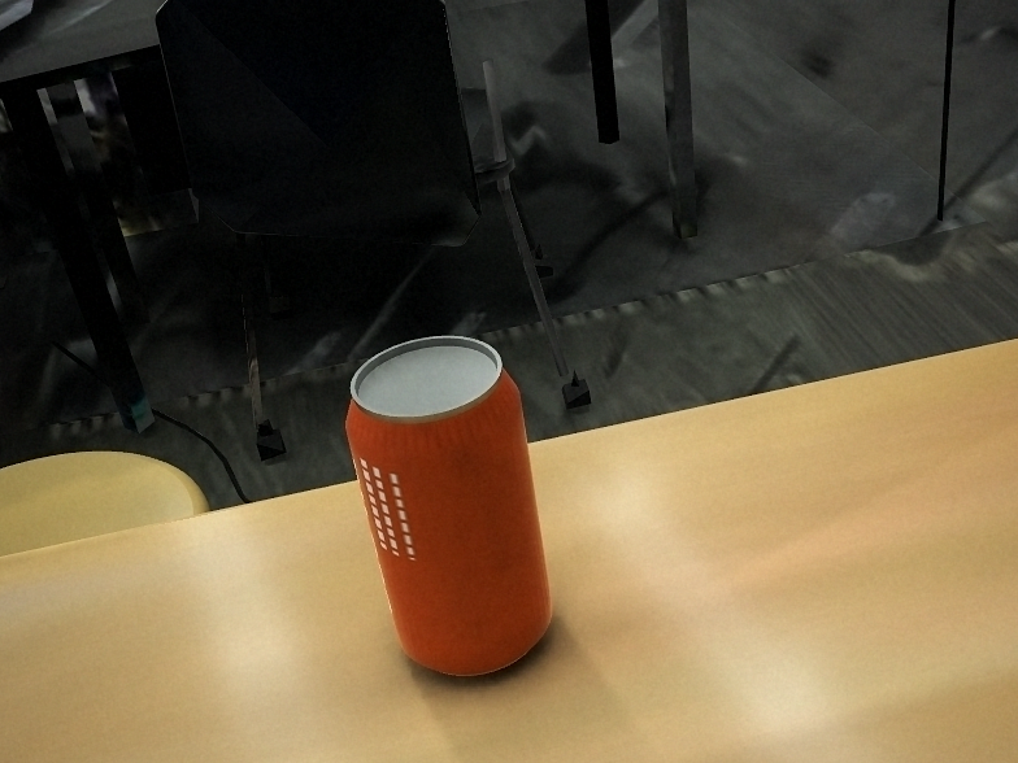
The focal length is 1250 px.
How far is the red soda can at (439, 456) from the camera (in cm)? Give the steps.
Real size ≈ 13.3 cm
Edge pixels: (421, 338), (473, 675)
Size in the image = √((473 - 421)² + (675 - 338)²) = 341 px
Depth = focal length × real size / size in the image = 1250 × 13.3 / 341 = 48.8 cm
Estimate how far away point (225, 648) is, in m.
0.53
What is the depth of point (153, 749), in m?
0.49
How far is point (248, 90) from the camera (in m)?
2.02
